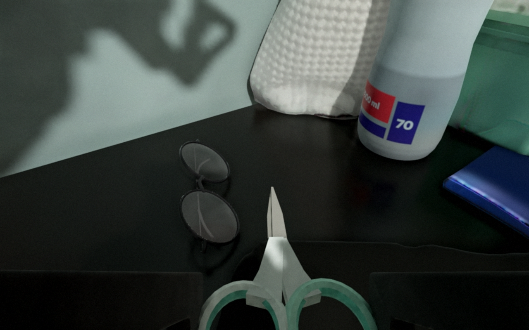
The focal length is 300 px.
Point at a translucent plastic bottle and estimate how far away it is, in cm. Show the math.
Position in the image: (420, 54)
Endpoints: (375, 55), (461, 86)
Size in pixels = sqrt((461 - 375)^2 + (86 - 55)^2) = 91 px
Physical size: about 7.8 cm
Distance from the camera = focal length * physical size / size in pixels = 300 * 7.8 / 91 = 25.7 cm
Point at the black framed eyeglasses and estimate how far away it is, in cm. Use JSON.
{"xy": [221, 225], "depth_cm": 22.6}
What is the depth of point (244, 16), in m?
0.350
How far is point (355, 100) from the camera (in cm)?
35.5
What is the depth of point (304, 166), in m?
0.302
